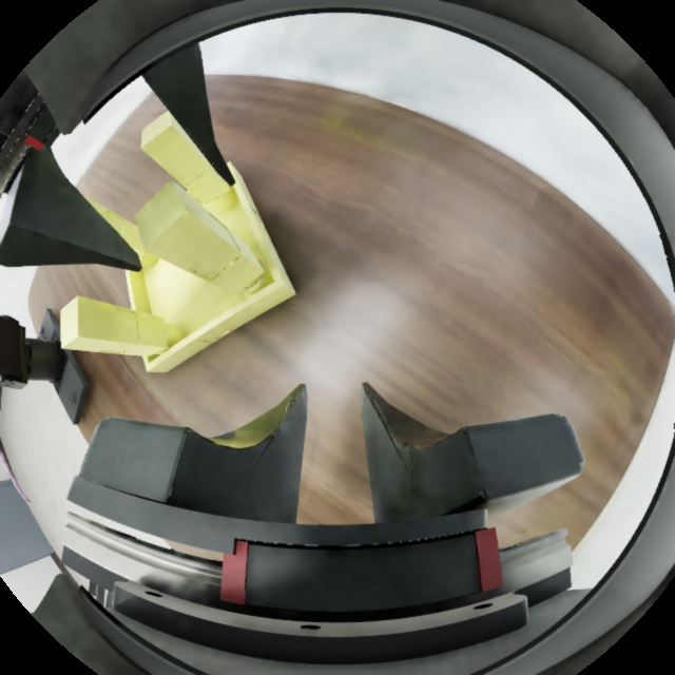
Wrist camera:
How far back from the lens is the yellow table leg near x=147, y=334?
20.5 centimeters or so.
Quick check: how far is the yellow table leg near x=147, y=334 from the spot at pixel x=640, y=324?
Just about 49.4 centimeters.
Is the spot at pixel x=83, y=288 nearer to the point the photo was taken from than the spot at pixel x=485, y=379?
No
Find out if the spot at pixel x=640, y=324 is farther than 8.9 centimeters from the camera
Yes
Please tell me the depth of the spot at pixel x=147, y=109 as seen from the camera.
Somewhere near 35.0 centimeters.
How far into the scene is the spot at pixel x=225, y=242, counting from the camera?
About 15.1 centimeters from the camera.
